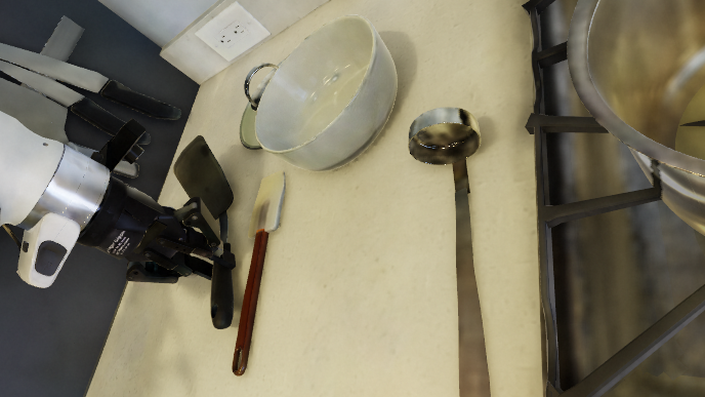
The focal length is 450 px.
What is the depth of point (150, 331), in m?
0.646
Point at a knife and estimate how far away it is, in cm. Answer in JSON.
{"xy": [4, 52], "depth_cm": 69.0}
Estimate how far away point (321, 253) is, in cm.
46.8
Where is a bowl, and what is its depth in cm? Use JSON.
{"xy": [308, 111], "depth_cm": 59.1}
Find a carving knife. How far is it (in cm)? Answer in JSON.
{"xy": [58, 90], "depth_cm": 73.8}
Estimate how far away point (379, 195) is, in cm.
44.7
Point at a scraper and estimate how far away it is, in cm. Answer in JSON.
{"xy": [270, 214], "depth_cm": 54.8}
